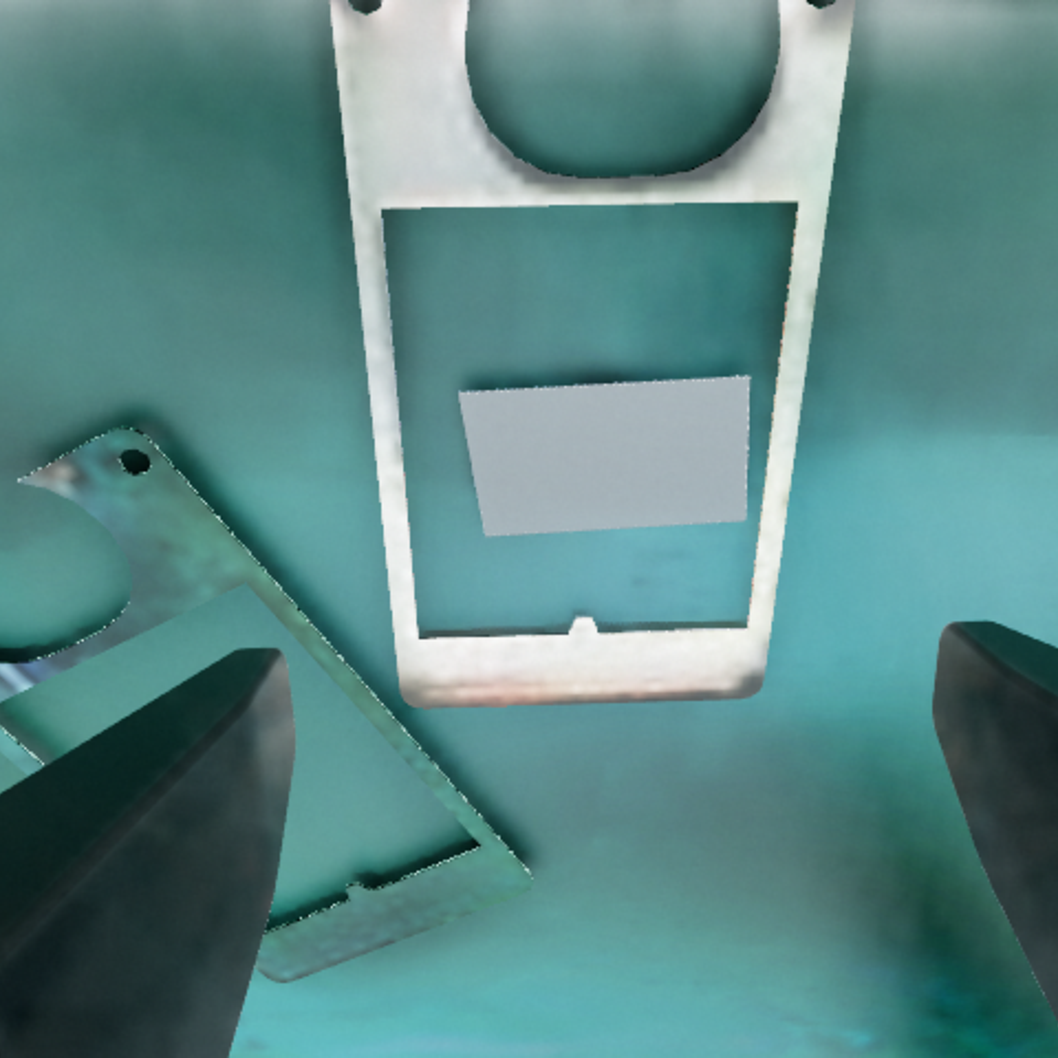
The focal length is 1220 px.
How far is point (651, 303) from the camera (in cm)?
13.5
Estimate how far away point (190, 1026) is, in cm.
8.2
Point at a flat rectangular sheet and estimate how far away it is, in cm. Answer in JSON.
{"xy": [536, 477], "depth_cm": 14.5}
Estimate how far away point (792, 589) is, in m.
0.160
